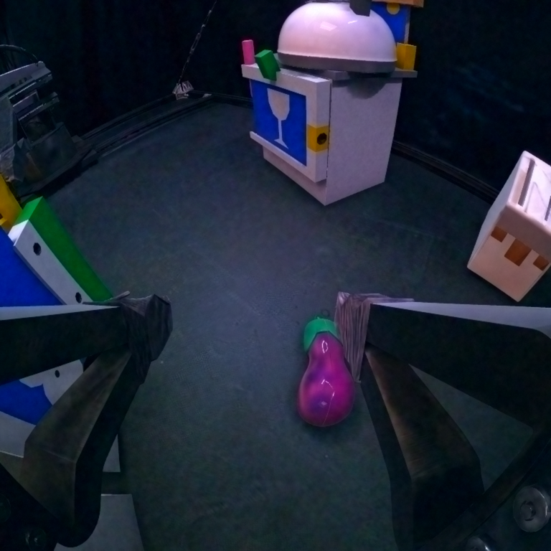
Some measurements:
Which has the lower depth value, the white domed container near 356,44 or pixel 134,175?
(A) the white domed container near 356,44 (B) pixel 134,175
(A)
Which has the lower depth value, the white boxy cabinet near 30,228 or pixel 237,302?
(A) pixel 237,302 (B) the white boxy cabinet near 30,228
(B)
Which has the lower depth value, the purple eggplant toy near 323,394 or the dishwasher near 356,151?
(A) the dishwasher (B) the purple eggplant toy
(B)
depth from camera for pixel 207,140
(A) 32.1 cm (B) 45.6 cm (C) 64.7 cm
(B)
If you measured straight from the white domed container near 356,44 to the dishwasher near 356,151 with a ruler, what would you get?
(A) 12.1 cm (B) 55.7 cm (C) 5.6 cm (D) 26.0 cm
(A)
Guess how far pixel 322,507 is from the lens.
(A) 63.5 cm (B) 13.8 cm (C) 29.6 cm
(B)
